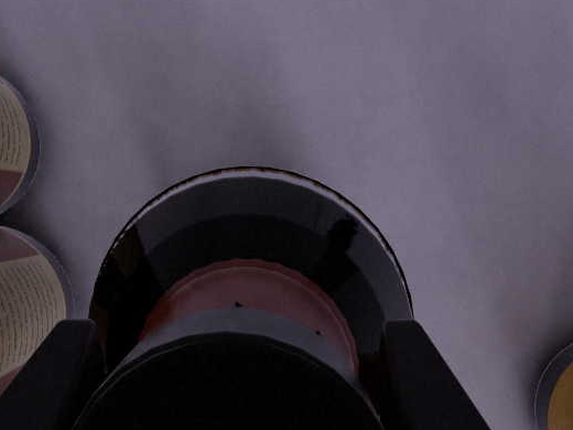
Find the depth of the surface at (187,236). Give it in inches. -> 5.5 in
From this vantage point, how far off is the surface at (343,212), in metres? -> 0.156 m
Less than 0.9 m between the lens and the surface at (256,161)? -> yes
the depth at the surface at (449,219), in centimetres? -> 34.7 cm
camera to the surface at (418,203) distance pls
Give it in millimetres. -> 346 mm
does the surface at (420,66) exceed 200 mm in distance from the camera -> yes
